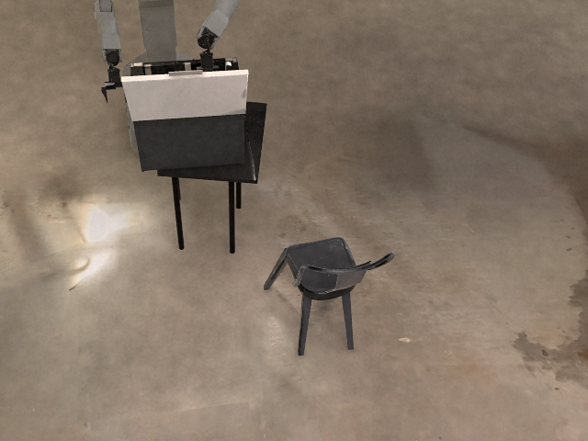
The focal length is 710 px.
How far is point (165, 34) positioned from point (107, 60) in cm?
51.8

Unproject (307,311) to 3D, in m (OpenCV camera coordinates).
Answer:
(0.066, 0.450, 3.485)

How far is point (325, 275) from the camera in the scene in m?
3.451

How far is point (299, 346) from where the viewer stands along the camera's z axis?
3611 millimetres

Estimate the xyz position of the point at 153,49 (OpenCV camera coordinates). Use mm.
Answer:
(-792, -968, 4000)

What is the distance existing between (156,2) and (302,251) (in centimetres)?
152.4

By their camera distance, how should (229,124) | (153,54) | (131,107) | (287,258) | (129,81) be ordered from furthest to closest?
1. (153,54)
2. (287,258)
3. (229,124)
4. (131,107)
5. (129,81)

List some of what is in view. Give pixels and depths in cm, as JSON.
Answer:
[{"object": "large metal box", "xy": [187, 108], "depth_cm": 305.3}, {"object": "dark grey metal chair", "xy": [319, 282], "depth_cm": 341.9}]

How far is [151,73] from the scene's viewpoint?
3357 millimetres

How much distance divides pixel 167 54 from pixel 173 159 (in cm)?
94.1

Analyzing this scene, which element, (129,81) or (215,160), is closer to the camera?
(129,81)

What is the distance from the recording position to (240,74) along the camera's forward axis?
2833 millimetres

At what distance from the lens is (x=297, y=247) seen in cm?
354.5

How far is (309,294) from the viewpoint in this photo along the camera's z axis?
339.4cm

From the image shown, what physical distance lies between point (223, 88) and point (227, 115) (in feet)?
1.029

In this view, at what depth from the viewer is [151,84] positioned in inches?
110.73

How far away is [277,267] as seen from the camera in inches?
144.86

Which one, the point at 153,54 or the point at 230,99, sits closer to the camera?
the point at 230,99
